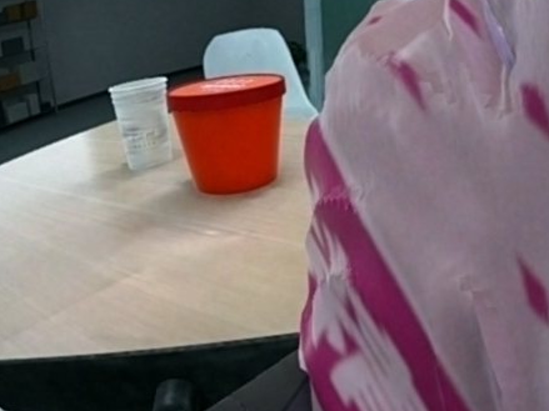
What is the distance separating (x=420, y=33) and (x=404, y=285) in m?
0.034

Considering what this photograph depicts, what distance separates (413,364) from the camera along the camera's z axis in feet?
0.215

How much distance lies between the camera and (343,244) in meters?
0.070

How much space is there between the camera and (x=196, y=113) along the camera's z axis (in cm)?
43.9

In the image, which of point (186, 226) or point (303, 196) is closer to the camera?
point (186, 226)

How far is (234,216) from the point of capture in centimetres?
42.8

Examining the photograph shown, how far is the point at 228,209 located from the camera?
445mm

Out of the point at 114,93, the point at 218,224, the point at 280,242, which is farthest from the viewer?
the point at 114,93

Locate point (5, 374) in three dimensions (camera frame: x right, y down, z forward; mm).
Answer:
(-133, 76, 207)

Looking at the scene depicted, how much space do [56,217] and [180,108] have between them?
17.7cm

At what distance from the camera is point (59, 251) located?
1.337ft

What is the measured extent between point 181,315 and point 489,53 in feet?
0.878

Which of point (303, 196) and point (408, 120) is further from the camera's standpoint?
point (303, 196)

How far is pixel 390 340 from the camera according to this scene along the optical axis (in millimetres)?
67

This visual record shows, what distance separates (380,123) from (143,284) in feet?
0.997

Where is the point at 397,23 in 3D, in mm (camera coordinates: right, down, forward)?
(17, -26, 66)

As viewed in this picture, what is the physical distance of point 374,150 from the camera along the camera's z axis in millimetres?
62
